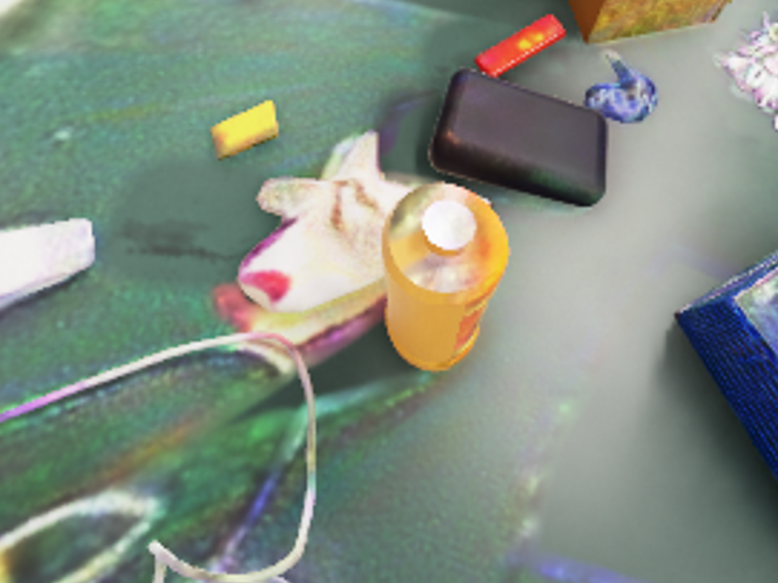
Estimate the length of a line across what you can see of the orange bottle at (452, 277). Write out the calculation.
True size ≈ 6.1 cm
Opposite edges: (384, 277), (502, 277)
Size in the image = 502 − 384 = 118 px
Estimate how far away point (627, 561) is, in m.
0.506
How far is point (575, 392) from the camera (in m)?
0.544
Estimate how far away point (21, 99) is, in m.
0.578
